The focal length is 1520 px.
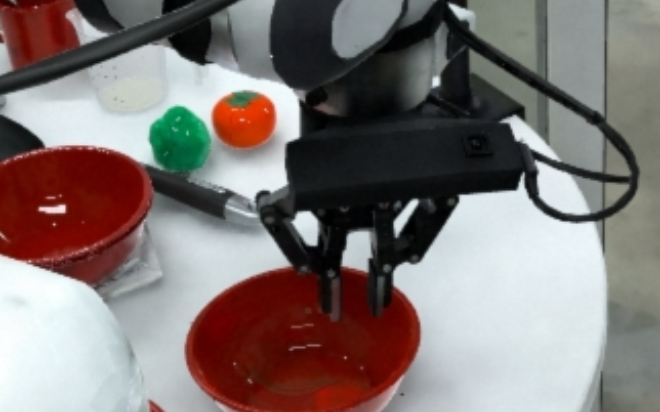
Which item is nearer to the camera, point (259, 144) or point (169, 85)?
point (259, 144)

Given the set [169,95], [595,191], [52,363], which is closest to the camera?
[52,363]

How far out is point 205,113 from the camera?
4.643 feet

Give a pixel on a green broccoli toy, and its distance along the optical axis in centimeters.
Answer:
(175, 136), 131.3 centimeters

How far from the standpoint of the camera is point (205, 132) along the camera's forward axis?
4.348 feet

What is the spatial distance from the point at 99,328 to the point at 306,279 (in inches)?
29.05

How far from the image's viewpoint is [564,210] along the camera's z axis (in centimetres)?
124.0

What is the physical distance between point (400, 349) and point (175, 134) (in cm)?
34.8

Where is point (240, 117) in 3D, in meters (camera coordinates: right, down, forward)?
(-0.078, -0.077, 1.331)

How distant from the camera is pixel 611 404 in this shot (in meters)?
2.099

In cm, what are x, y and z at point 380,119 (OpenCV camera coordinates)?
(2.9, -5.0, 89.0)

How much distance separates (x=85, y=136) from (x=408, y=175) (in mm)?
617

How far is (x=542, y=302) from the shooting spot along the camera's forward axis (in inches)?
45.11

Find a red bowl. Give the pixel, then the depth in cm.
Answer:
(103,185), 126.4 cm

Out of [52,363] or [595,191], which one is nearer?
[52,363]

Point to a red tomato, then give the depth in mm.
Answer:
(234, 119), 1331 mm

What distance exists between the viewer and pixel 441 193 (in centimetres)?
86.5

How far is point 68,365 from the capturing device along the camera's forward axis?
0.360 m

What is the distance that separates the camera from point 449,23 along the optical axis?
0.915 metres

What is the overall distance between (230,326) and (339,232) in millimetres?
169
